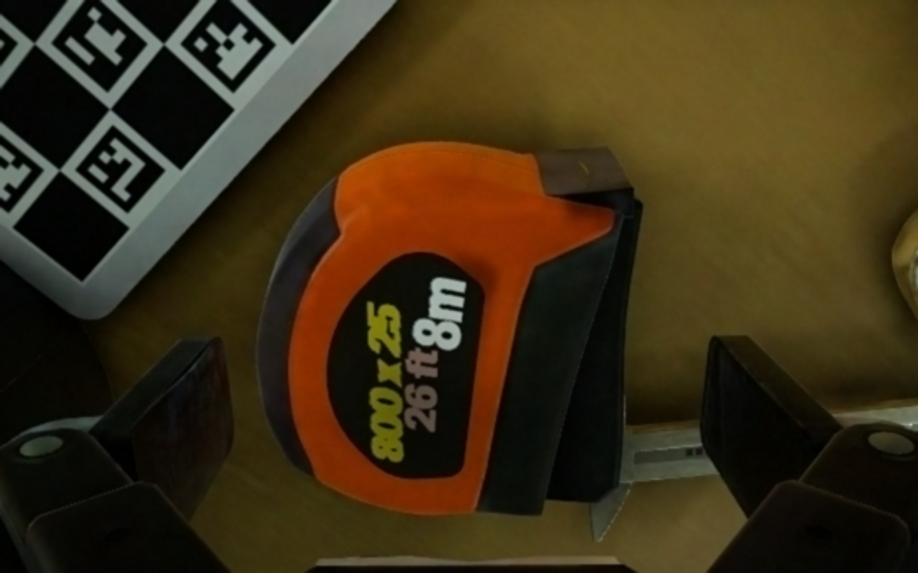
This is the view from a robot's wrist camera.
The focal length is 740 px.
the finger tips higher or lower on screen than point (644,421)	higher
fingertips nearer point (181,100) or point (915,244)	point (181,100)
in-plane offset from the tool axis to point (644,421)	right: 0.05 m, down: 0.04 m
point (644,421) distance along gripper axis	0.05 m
